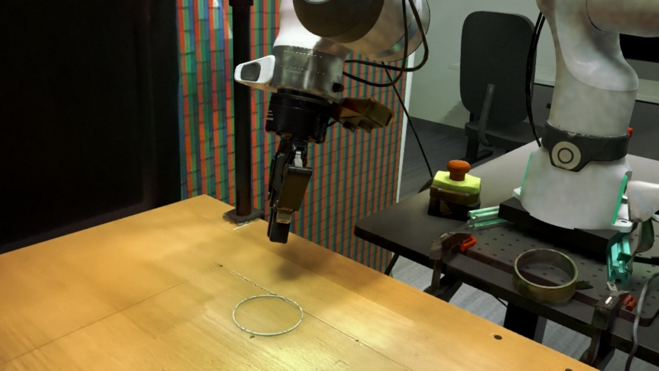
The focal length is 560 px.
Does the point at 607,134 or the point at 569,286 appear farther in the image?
the point at 607,134

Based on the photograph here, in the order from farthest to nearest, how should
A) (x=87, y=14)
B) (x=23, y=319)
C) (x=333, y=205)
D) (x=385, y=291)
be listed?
(x=333, y=205), (x=87, y=14), (x=385, y=291), (x=23, y=319)

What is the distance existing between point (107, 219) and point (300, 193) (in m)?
0.516

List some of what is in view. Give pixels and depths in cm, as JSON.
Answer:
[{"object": "stop button", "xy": [457, 198], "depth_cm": 96.2}]

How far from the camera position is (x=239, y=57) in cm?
79.6

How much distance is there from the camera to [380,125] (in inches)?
25.58

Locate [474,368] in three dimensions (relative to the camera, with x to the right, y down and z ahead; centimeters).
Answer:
(15.0, 18.9, 57.8)

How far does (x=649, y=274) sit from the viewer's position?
804 mm

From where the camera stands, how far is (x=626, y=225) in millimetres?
829

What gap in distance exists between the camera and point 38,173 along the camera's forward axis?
0.851 meters

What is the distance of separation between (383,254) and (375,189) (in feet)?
0.909

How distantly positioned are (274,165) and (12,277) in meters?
0.351

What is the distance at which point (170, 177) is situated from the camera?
3.698ft

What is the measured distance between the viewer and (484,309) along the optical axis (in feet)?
7.479

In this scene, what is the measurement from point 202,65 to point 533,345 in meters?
0.887

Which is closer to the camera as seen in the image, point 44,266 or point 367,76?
point 44,266

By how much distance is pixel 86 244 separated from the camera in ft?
2.559

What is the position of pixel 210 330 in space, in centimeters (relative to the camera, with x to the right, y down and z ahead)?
(-13.0, 15.8, 61.1)
